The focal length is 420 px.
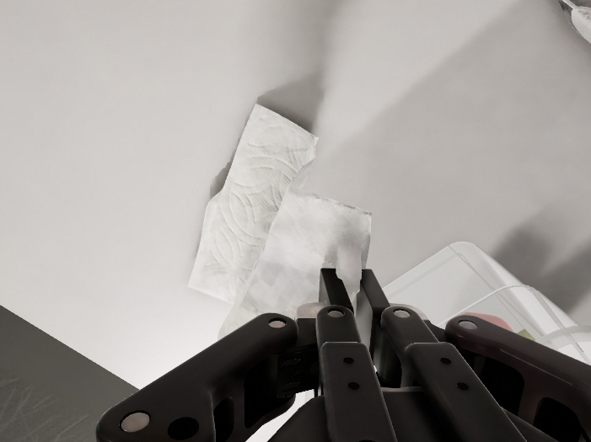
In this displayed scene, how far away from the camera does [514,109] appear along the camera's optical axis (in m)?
0.250

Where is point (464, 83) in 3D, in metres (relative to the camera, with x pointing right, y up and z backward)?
(0.098, 0.080, -0.243)

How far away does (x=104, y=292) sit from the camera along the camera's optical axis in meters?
0.312

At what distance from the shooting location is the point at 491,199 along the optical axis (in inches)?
11.02

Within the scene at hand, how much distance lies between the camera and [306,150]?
24.3 cm

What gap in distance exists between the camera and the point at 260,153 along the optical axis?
0.833 feet

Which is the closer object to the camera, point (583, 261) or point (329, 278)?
point (329, 278)

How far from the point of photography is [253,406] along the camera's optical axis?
11.9 cm

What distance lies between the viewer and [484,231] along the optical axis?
292 mm

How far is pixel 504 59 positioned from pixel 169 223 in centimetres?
23.0

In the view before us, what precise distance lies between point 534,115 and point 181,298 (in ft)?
0.886

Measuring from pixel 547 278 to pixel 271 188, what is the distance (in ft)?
0.732

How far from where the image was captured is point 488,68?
23.9 centimetres

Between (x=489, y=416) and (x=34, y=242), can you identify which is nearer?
(x=489, y=416)

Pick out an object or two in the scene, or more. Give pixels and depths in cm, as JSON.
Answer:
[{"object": "crumpled paper towel", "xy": [283, 229], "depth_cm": 16.0}]

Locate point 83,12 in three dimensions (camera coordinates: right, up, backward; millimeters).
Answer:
(-111, 110, -221)

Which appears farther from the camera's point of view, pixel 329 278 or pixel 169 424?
pixel 329 278

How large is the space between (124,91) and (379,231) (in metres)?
0.184
